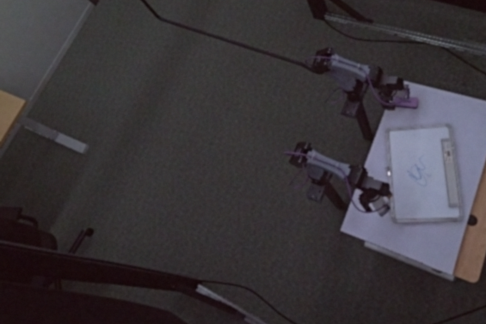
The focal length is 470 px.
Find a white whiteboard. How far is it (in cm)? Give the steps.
Pixel: (427, 185)
Opposite edges: (418, 125), (427, 222)
Size in pixels = √((427 − 418)² + (222 − 125)²) = 97 px
Physical size ≈ 45.3 cm
Depth = focal length × physical size ÷ size in pixels = 470 × 45.3 ÷ 97 = 219.5 cm
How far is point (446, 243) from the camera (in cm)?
201.1
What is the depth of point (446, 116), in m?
2.228
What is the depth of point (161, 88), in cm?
353.8
